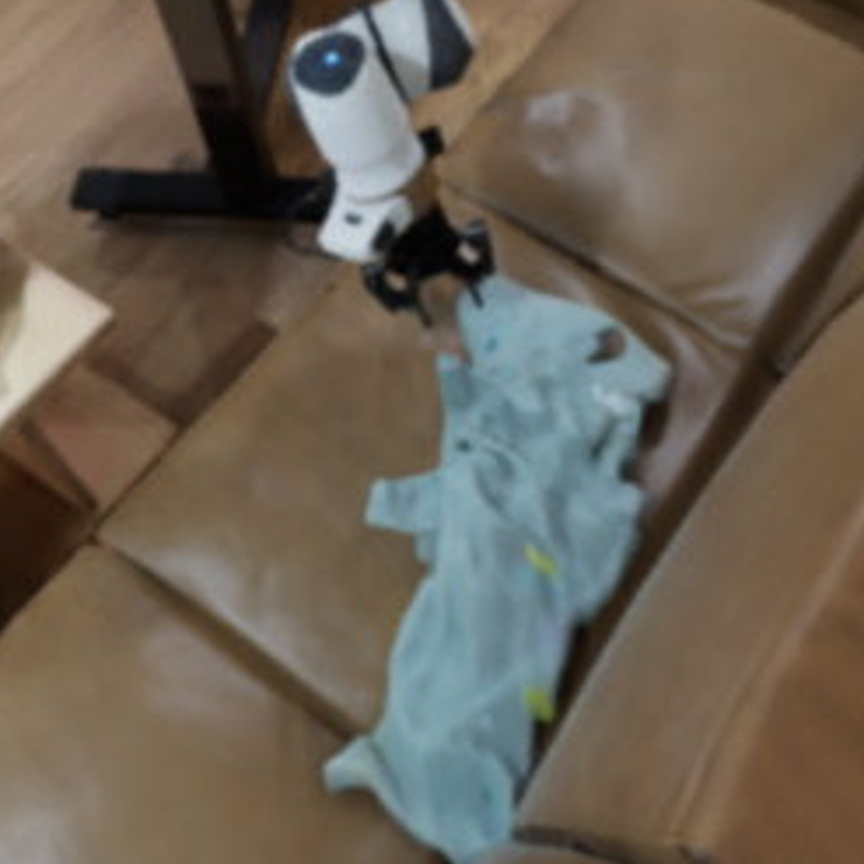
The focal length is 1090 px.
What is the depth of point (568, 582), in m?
1.069
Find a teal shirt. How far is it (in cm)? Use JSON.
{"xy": [480, 606], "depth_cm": 102.2}
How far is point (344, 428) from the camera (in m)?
1.189
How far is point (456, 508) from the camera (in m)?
1.059
